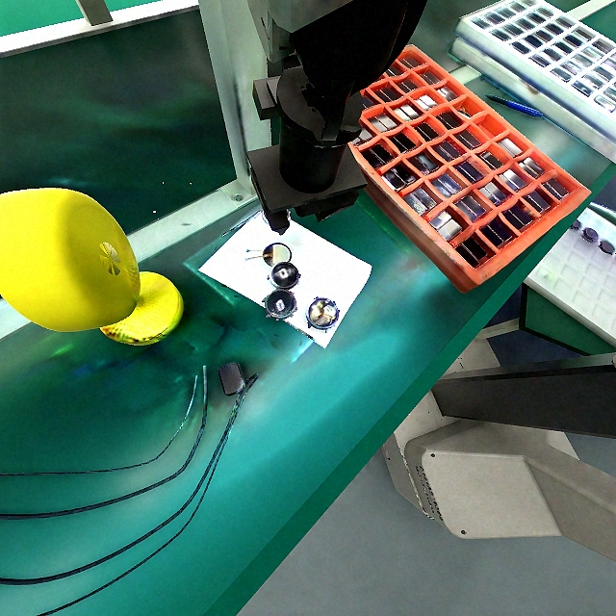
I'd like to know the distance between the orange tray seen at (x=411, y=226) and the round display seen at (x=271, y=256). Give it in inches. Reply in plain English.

The orange tray seen at (x=411, y=226) and the round display seen at (x=271, y=256) are 9 in apart.

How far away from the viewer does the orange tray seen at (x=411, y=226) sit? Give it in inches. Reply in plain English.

In camera coordinates, the orange tray seen at (x=411, y=226) has a depth of 15 in.

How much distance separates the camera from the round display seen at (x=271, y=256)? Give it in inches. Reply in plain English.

The camera sees the round display seen at (x=271, y=256) at a depth of 14 in.

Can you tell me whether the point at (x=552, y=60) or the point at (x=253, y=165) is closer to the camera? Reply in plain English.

Between the point at (x=552, y=60) and the point at (x=253, y=165), the one that comes first in depth is the point at (x=253, y=165).

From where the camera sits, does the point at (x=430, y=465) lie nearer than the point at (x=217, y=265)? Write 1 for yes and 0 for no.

0

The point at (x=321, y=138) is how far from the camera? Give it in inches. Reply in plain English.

The distance from the camera to the point at (x=321, y=138) is 6 in.

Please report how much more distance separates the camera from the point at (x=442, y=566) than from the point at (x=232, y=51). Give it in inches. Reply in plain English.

Taking the point at (x=232, y=51) as the reference, the point at (x=442, y=566) is farther away by 26 in.

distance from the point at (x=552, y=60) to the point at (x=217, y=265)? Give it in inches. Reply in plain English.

The point at (x=217, y=265) lies at a distance from the point at (x=552, y=60) of about 36 in.

